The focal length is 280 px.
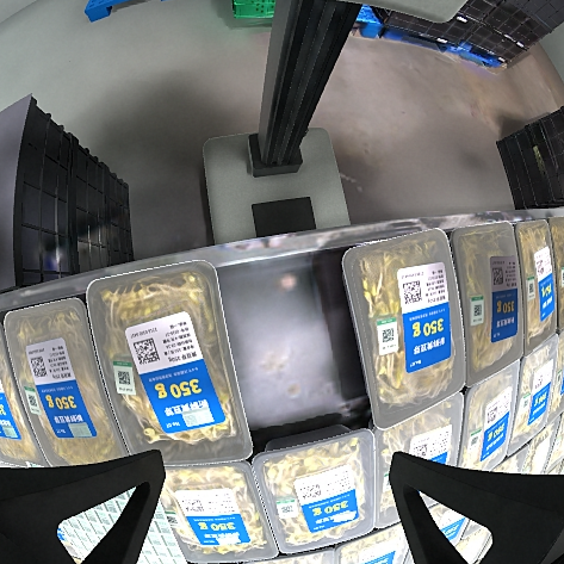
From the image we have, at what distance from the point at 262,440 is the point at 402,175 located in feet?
4.146

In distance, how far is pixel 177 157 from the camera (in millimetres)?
1028

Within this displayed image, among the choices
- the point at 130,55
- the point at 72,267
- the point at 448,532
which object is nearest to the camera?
the point at 448,532

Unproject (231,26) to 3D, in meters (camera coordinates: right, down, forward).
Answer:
(-0.278, -1.408, 1.056)

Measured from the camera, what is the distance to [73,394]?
193 mm

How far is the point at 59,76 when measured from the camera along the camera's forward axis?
36.18 inches

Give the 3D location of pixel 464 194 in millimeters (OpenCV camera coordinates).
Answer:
(979, -464, 1216)

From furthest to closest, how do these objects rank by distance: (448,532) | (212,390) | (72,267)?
(72,267) > (448,532) > (212,390)

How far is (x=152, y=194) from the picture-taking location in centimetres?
101.5

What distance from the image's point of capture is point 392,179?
1.154 metres

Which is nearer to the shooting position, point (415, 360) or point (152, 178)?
point (415, 360)

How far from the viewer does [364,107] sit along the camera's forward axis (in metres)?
1.143

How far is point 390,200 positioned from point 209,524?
1263 millimetres

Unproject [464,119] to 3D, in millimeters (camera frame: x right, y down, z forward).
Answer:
(1119, -991, 1238)

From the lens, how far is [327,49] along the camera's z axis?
0.338 m

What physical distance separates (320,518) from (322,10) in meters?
0.638

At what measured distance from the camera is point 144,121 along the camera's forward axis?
100.6 cm

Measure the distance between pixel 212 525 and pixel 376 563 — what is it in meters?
0.263

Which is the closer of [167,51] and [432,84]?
[167,51]

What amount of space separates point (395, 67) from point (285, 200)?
1211mm

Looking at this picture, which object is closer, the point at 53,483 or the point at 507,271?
the point at 53,483

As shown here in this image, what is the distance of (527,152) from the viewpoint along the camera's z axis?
1.054 meters

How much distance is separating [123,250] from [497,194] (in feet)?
6.433
